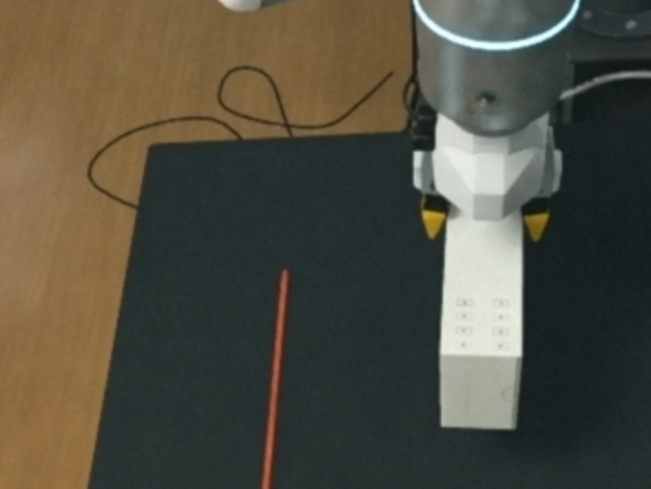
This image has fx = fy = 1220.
The estimated depth of the thin red strand near (x=272, y=416) from the camera is 1124 mm.
The camera depth at the spot at (x=500, y=436) is 1083 mm.
The long white box near (x=476, y=389) lies at roughly 940 mm from the camera.
The actual distance between the long white box near (x=476, y=389) and the thin red strand near (x=272, y=416) is close to 253 mm.
The distance from the camera to the spot at (x=349, y=382) comes out to 1139 mm.
